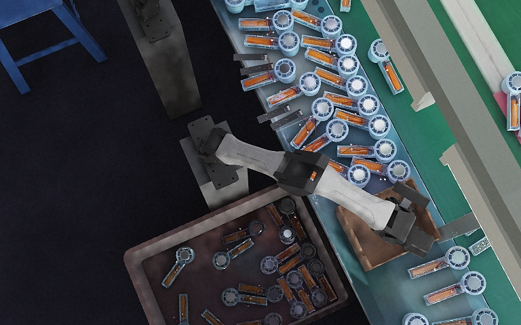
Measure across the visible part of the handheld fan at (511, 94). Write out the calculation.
Physical span ~ 15.4 cm
Edges: (511, 73), (511, 129)
Span in pixels = 129 - 73 = 56 px
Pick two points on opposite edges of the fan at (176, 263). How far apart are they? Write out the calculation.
Physical span ~ 14.6 cm
Edges: (162, 280), (191, 248)
Span in pixels = sqrt((191 - 162)**2 + (280 - 248)**2) = 43 px
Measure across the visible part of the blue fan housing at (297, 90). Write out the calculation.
Physical span ~ 14.7 cm
Edges: (274, 106), (319, 77)
Span in pixels = sqrt((319 - 274)**2 + (106 - 77)**2) = 54 px
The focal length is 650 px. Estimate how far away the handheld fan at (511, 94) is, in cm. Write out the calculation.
Distance from the camera = focal length * physical span / span in pixels = 650 * 15.4 / 56 = 178.8 cm
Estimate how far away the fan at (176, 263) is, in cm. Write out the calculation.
Distance from the camera = focal length * physical span / span in pixels = 650 * 14.6 / 43 = 220.7 cm
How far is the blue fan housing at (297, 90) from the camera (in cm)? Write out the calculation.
Distance from the camera = focal length * physical span / span in pixels = 650 * 14.7 / 54 = 176.9 cm
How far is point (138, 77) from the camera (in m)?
2.626
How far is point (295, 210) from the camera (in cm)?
226.2
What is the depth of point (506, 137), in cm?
177.5
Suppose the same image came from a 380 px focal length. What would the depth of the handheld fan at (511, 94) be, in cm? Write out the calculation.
Distance from the camera = focal length * physical span / span in pixels = 380 * 15.4 / 56 = 104.5 cm
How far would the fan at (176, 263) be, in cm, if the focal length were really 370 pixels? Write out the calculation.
Distance from the camera = focal length * physical span / span in pixels = 370 * 14.6 / 43 = 125.6 cm
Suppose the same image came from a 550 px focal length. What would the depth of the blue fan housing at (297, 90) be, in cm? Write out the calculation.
Distance from the camera = focal length * physical span / span in pixels = 550 * 14.7 / 54 = 149.7 cm
